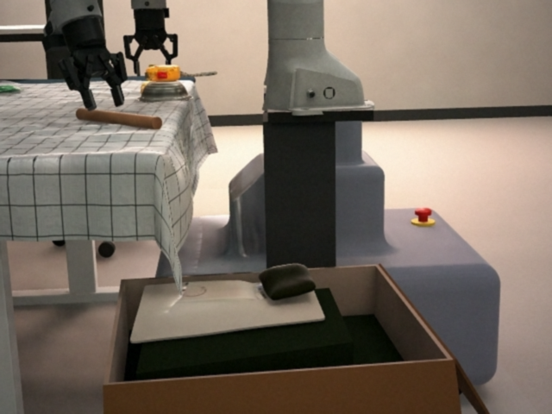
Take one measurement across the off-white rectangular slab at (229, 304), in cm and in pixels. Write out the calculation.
Actual size ≈ 27.0 cm
Edge pixels: (137, 314), (315, 295)
Apparent size = √((315 − 137)² + (314 − 295)²) = 179 px
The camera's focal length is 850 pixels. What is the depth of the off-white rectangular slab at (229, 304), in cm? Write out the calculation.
Depth = focal length × actual size ÷ apparent size = 850 × 27.0 ÷ 179 = 128.2 cm
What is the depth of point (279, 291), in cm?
126.1
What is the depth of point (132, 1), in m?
2.13
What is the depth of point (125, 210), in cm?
129.7
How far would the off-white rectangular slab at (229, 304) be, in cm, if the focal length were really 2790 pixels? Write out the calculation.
Depth = focal length × actual size ÷ apparent size = 2790 × 27.0 ÷ 179 = 420.8 cm
